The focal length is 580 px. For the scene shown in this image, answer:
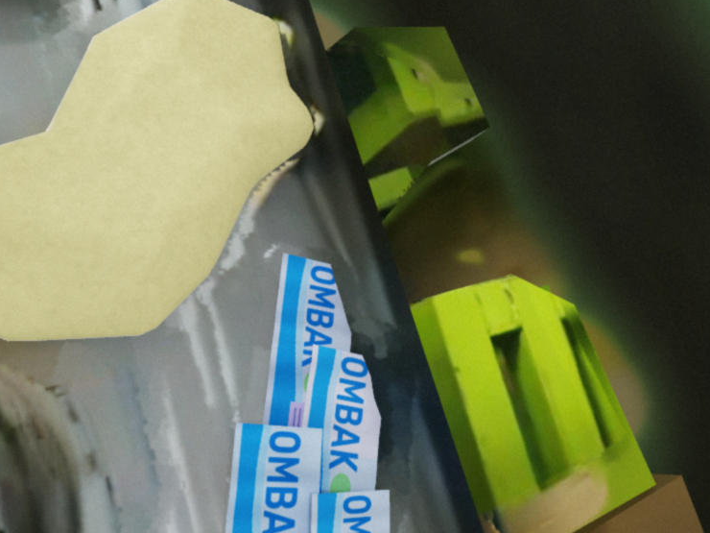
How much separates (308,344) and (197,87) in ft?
0.314

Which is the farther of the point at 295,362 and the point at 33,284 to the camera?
the point at 295,362

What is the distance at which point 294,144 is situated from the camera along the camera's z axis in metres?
0.215

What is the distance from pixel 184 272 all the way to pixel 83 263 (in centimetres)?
3.0

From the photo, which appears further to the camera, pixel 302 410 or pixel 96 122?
pixel 302 410

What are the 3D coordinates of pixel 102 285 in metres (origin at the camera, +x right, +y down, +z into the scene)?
(-0.074, 0.006, 0.166)

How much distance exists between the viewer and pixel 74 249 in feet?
0.538

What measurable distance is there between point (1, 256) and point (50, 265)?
1.3 centimetres

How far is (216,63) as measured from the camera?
0.200 meters

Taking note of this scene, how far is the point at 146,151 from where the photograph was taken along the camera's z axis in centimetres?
17.8

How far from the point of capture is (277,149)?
20.8 centimetres

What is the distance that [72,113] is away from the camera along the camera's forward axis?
0.176 meters

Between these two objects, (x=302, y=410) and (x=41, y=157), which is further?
(x=302, y=410)

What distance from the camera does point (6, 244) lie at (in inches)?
6.21

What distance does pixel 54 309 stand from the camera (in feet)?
0.529

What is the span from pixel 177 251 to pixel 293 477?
8.1 cm

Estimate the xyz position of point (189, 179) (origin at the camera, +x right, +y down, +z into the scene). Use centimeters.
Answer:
(-5.3, -2.8, 18.2)
